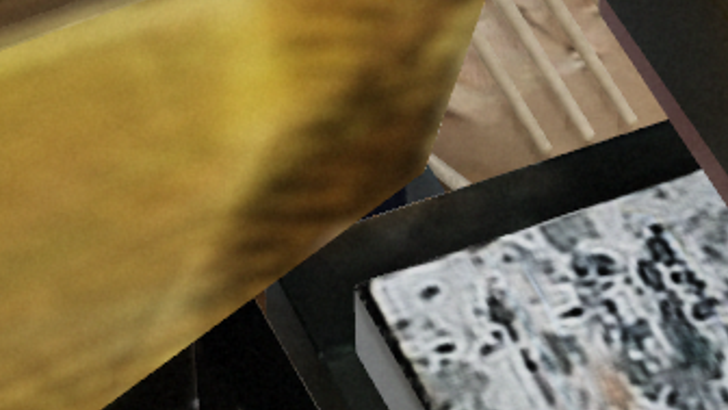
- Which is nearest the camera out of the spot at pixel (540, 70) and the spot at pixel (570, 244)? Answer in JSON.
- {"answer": "spot at pixel (570, 244)"}
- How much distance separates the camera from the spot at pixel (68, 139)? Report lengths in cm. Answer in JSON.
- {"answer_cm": 35.5}
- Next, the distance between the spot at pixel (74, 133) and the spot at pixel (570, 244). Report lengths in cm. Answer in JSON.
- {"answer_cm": 21.3}
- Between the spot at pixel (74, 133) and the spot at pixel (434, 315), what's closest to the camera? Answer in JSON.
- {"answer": "spot at pixel (74, 133)"}
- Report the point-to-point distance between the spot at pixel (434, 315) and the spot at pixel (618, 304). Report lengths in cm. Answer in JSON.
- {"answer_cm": 3.2}
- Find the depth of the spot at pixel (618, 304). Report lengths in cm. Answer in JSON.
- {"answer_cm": 54.7}
